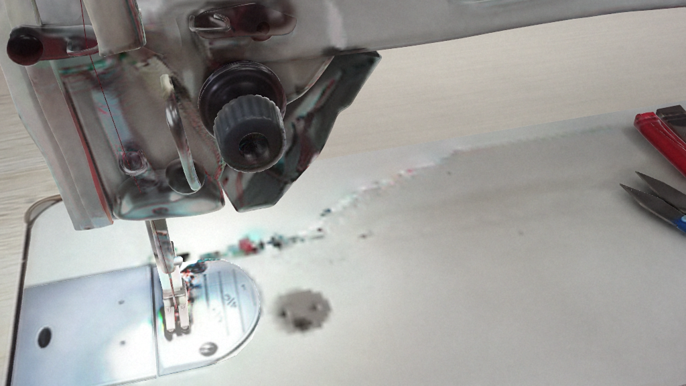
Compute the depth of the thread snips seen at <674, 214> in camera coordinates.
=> 344 millimeters
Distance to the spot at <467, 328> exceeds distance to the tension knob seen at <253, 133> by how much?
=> 111 millimeters
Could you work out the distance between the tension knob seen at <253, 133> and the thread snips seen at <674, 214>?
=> 237 millimeters
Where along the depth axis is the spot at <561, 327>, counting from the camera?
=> 298 millimeters
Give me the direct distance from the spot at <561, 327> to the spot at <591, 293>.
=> 25 millimeters
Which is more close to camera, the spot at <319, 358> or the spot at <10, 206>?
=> the spot at <319, 358>
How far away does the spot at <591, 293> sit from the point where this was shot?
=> 312 millimeters
